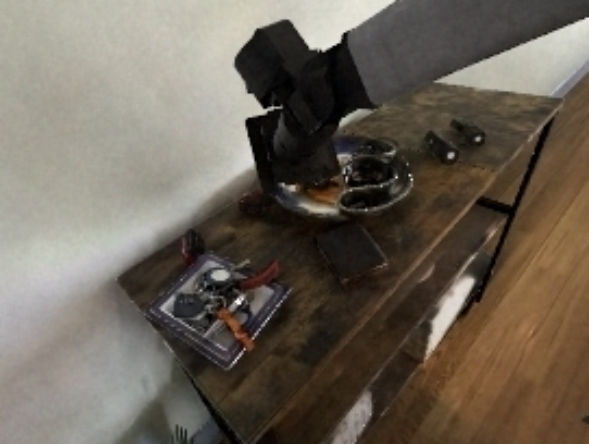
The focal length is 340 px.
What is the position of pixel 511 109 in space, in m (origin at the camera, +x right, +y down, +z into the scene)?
(0.498, -0.265, 0.867)

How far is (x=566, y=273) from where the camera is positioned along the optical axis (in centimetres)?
142.0

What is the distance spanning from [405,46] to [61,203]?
464mm

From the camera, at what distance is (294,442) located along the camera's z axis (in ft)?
2.12

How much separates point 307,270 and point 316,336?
0.367 feet

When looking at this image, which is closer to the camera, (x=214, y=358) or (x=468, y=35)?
(x=468, y=35)

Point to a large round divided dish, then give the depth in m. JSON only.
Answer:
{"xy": [394, 162], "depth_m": 0.683}

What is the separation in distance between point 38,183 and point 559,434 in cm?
135.6

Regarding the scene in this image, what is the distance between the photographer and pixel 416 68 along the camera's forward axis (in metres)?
0.23

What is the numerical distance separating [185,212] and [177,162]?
9.9cm

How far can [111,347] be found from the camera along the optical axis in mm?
599

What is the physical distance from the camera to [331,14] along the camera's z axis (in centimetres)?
69.1

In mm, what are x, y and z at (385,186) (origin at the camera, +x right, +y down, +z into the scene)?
(144, -61, 595)

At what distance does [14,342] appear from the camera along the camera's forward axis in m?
0.46

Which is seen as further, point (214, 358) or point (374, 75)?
point (214, 358)

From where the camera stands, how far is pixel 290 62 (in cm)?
30.8

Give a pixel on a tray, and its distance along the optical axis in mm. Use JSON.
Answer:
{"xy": [161, 307], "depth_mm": 462}

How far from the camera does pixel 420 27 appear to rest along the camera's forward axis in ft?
0.70
